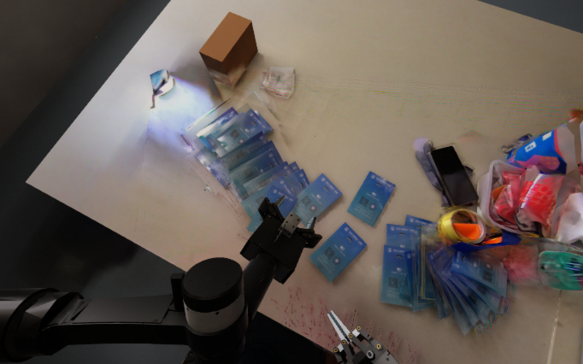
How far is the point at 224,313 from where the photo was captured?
231 mm

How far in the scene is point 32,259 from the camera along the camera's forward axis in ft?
4.498

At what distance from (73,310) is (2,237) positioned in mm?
1862

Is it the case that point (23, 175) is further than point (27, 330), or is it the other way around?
point (23, 175)

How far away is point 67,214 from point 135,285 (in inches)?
24.05

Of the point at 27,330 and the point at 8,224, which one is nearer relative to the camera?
the point at 27,330

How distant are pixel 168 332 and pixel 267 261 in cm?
16.6

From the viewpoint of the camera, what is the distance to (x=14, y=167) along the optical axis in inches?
59.97

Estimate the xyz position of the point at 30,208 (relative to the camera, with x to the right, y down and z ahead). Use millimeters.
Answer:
(-1553, 159, 1448)

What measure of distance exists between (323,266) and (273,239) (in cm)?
23.3

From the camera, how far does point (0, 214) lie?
4.741 feet

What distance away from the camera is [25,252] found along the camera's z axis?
138.2 centimetres

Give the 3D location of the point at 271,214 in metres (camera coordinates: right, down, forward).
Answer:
(-0.040, 0.066, 0.495)

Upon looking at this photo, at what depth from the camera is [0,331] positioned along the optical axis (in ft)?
0.731

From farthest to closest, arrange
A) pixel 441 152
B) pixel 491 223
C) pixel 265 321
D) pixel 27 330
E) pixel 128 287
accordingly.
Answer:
pixel 128 287
pixel 265 321
pixel 441 152
pixel 491 223
pixel 27 330

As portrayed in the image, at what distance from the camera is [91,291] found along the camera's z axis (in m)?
1.315

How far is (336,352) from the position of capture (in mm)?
446
